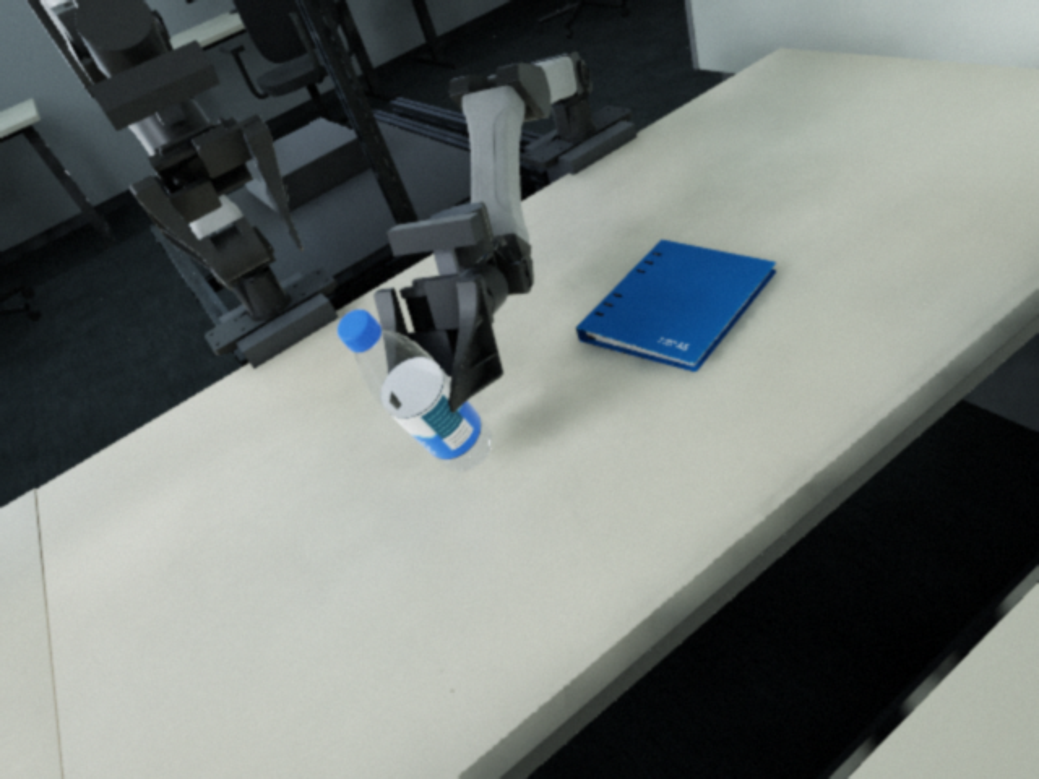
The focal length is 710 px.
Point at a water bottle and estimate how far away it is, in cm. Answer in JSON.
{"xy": [422, 385], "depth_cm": 60.1}
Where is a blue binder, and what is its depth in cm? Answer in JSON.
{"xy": [703, 297], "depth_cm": 79.8}
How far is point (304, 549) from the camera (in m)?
0.709
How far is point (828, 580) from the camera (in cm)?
132.1
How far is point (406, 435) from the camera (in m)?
0.795
